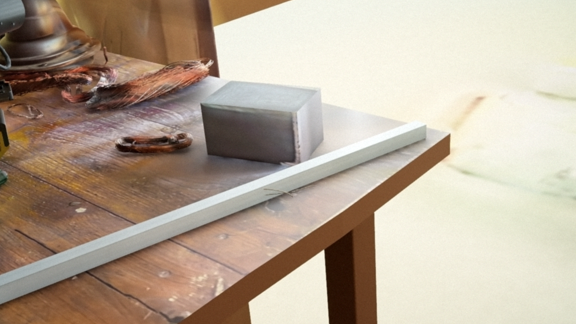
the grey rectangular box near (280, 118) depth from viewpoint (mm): 800
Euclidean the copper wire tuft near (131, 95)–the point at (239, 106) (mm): 291
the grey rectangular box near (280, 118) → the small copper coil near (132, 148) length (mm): 214
